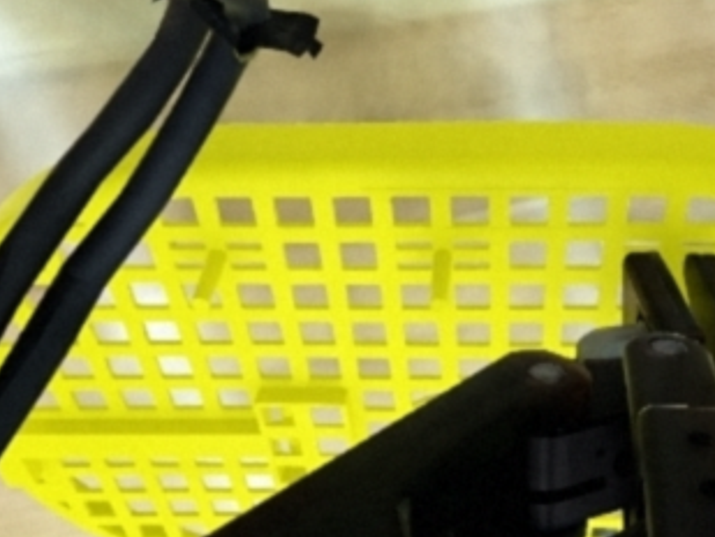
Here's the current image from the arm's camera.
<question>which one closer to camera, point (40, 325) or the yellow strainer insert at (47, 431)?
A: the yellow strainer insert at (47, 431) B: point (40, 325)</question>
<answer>B</answer>
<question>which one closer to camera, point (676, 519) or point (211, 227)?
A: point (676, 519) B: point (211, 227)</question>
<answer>A</answer>
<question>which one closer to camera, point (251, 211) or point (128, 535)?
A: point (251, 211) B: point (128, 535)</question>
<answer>B</answer>
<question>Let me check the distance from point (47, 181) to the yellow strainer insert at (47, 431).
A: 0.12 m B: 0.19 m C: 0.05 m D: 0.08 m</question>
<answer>A</answer>
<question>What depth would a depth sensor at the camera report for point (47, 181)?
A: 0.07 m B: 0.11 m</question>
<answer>B</answer>
